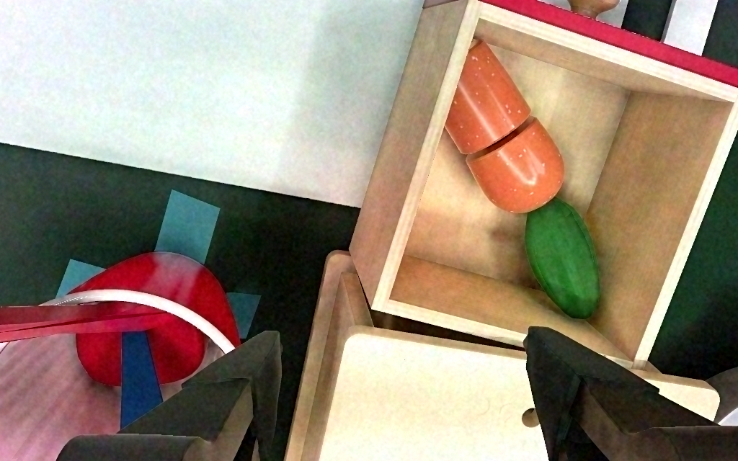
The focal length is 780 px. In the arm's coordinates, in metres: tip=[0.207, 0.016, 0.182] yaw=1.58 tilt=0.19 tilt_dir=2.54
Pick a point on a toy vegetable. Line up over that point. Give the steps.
Toy vegetable: at (565, 245)
Going straight down, the gripper lands at: (344, 194)
Offset right in the picture ~ 0.093 m
Offset up in the picture ~ -0.016 m
Picture right, in the arm's axes = (cos(yaw), sin(yaw)) = (cos(1.58), sin(1.58)) = (-0.009, 1.000)
Picture up, in the arm's axes = (-sin(yaw), cos(yaw)) = (-1.000, -0.009)
Move = offset right * picture right + offset up * picture up = 0.093 * (-0.009, 1.000) + (-0.016) * (-1.000, -0.009) = (0.015, 0.093) m
New position = tip + move = (0.207, 0.016) + (0.015, 0.093) = (0.222, 0.109) m
Distance to move = sqrt(0.015**2 + 0.093**2) = 0.094 m
Already lined up (within 0.02 m)? 0.094 >= 0.02, so no
